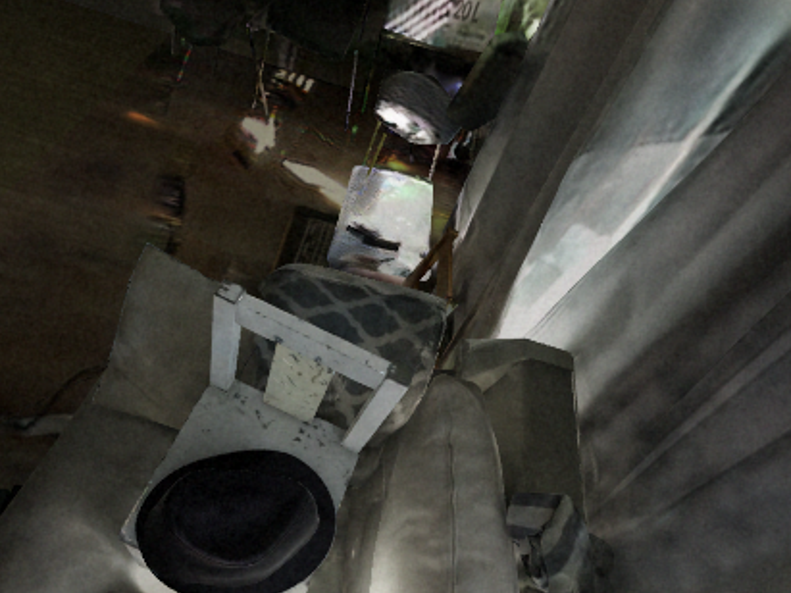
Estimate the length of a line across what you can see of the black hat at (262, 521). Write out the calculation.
True size ≈ 27.0 cm
Edge pixels: (140, 552), (333, 504)
Apparent size = sqrt((333 - 140)^2 + (552 - 504)^2) = 199 px
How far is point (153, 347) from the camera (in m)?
1.069
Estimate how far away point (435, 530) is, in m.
0.755
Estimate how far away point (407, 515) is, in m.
0.815
